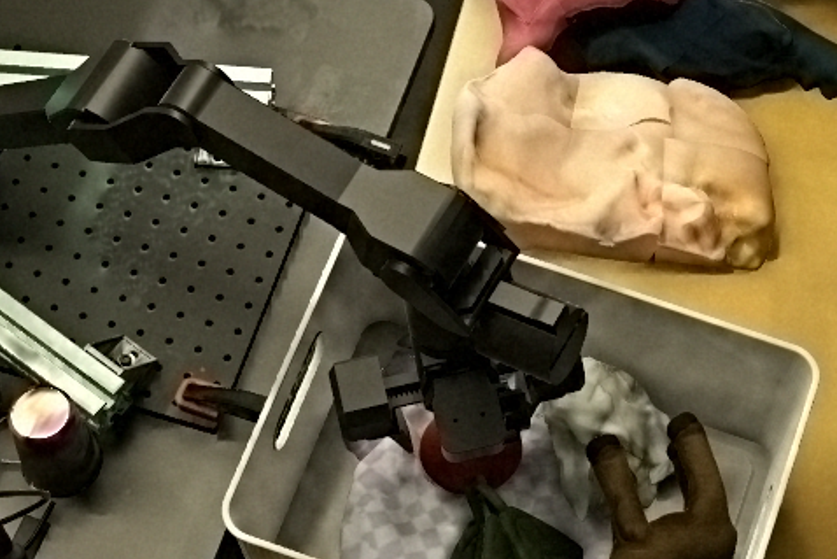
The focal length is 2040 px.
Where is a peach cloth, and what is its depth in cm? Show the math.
Location: (512, 134)
Edges: (451, 139), (768, 175)
Span in the image = √((768 - 451)² + (175 - 139)²) = 319 px
Real span ≈ 27.1 cm
Depth = focal length · real span / span in the image = 2040 · 27.1 / 319 = 173.3 cm
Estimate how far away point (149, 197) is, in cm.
173.0
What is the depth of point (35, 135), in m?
1.52
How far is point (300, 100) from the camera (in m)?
1.78
